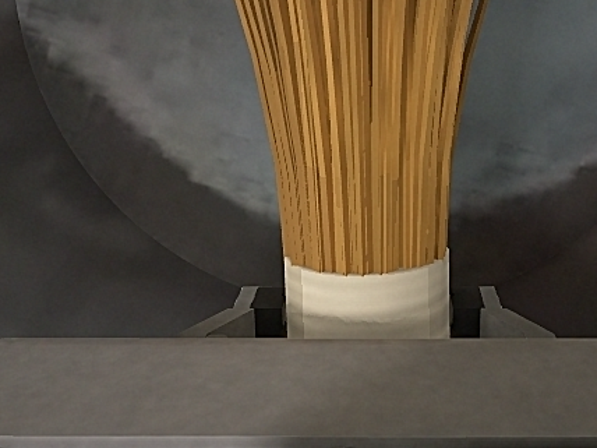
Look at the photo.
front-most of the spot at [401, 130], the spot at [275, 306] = spot at [401, 130]
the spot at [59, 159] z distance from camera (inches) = 12.6
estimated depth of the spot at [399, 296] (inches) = 7.3
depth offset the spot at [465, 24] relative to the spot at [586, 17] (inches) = -4.1
